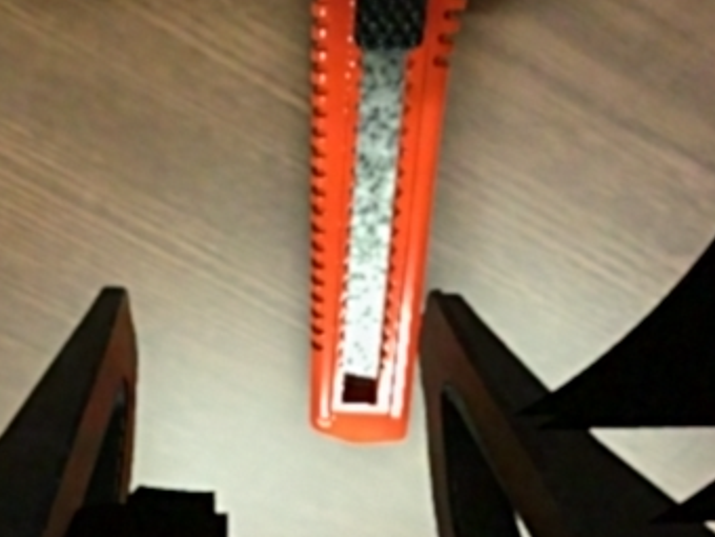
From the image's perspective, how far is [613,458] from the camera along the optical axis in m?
0.084

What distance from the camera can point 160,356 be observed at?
18.1 centimetres

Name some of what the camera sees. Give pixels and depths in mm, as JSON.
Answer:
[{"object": "red utility knife", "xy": [371, 173], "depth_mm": 154}]

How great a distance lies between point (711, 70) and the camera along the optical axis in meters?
0.157

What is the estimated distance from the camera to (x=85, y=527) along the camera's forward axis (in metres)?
0.016

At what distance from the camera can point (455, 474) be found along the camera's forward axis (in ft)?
0.356

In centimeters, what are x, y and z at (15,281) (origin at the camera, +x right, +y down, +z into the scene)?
(-8.5, 0.3, 16.8)

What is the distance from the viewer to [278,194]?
162 millimetres

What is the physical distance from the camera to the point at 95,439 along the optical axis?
0.276ft

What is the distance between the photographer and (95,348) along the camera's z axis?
0.298 feet
